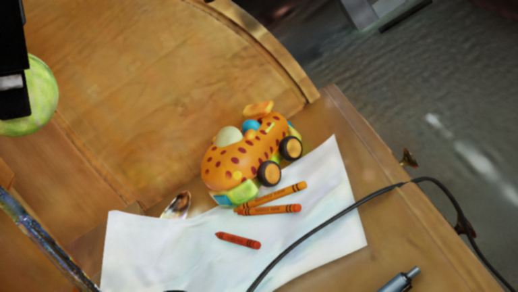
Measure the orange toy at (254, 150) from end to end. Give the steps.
Physical size ≈ 11.7 cm
Endpoints: (209, 193), (287, 121)
Size in pixels = √((287 − 209)² + (193 − 121)²) = 106 px
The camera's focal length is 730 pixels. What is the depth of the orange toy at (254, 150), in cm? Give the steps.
Depth = focal length × physical size ÷ size in pixels = 730 × 11.7 ÷ 106 = 80.6 cm
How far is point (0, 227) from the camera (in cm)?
80.4
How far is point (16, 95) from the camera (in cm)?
49.9
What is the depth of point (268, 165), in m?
0.766
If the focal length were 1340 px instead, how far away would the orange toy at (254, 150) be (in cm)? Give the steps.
Depth = focal length × physical size ÷ size in pixels = 1340 × 11.7 ÷ 106 = 147.9 cm
